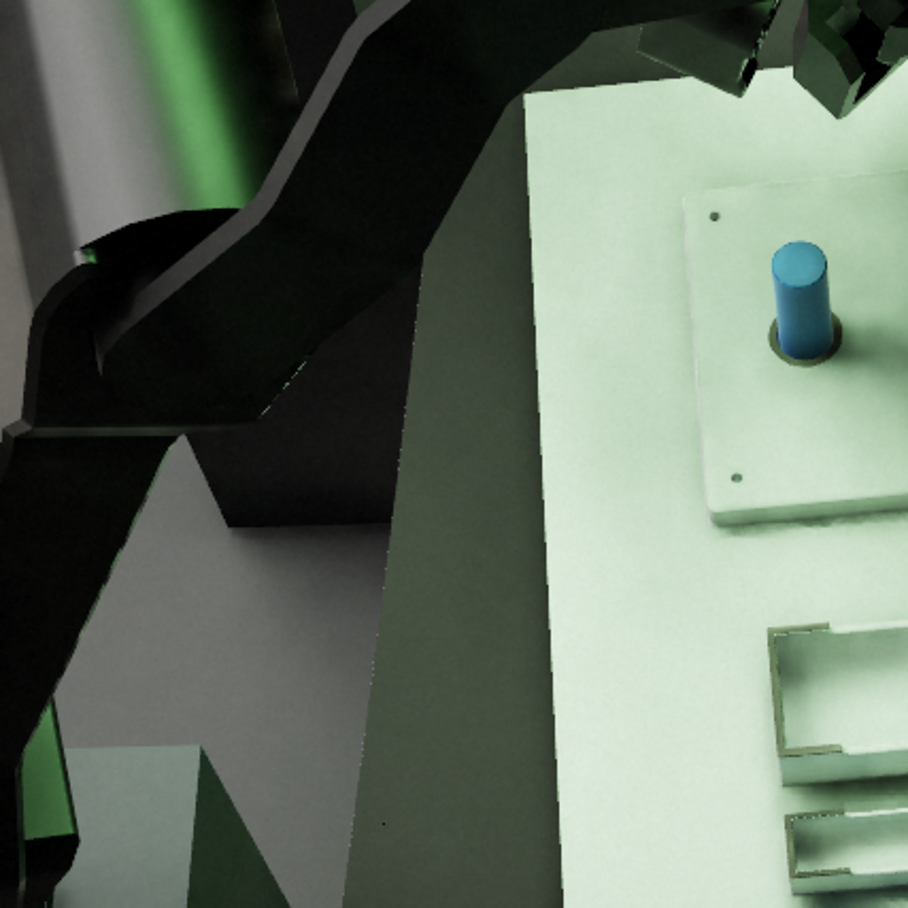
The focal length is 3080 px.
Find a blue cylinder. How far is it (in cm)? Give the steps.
Position in the image: (800, 313)
Opposite edges: (776, 302), (828, 297)
Size in pixels = sqrt((828 - 776)**2 + (302 - 297)**2) = 52 px
Physical size ~ 1.5 cm
Distance = focal length * physical size / size in pixels = 3080 * 1.5 / 52 = 88.8 cm
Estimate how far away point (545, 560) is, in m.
0.901
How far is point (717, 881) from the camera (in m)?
0.842
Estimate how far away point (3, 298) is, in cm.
57.2
